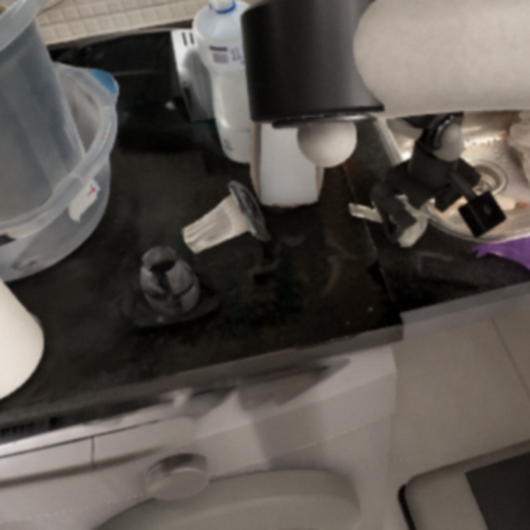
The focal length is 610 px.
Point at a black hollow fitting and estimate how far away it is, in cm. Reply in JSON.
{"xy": [155, 288], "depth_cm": 72.3}
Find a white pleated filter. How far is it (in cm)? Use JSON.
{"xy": [225, 224], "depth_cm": 79.6}
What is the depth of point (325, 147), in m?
0.35
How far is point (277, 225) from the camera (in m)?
0.86
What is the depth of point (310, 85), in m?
0.32
